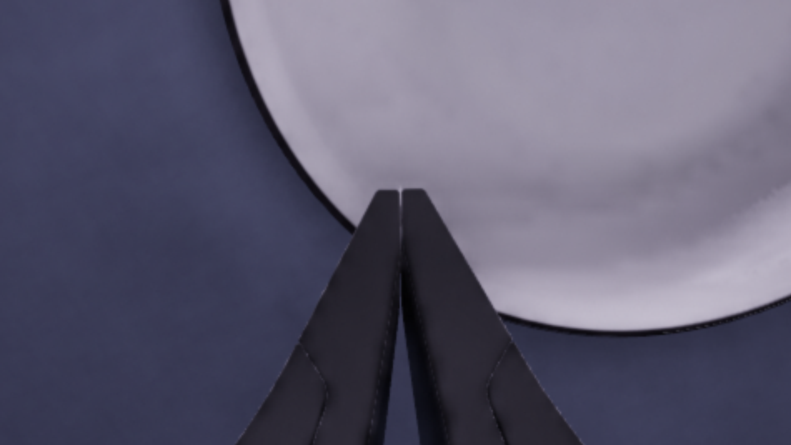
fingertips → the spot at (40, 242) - 11cm
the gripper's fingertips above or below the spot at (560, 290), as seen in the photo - above
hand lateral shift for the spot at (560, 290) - right: 4cm
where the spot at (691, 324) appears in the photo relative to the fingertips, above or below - below
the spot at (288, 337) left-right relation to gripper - left
